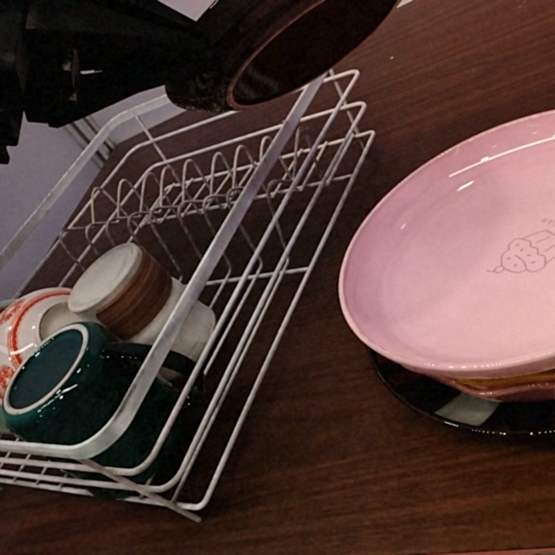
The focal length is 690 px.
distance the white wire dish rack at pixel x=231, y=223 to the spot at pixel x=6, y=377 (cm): 21.2
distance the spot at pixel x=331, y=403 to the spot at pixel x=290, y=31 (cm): 22.9
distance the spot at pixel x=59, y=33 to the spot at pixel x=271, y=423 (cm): 27.9
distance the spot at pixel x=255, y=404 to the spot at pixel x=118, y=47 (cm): 26.8
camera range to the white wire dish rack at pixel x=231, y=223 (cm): 43.3
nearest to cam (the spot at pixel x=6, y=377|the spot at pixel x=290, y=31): spot at pixel x=290, y=31
